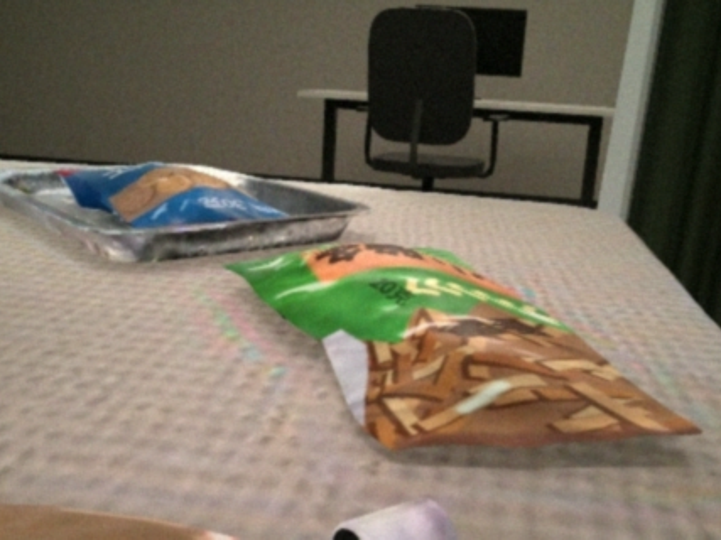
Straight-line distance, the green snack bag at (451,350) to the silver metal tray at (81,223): 22.4 centimeters.
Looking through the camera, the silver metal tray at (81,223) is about 39.0 centimeters away.
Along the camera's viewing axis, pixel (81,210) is 52.4 centimeters out.
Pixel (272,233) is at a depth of 44.1 centimeters.
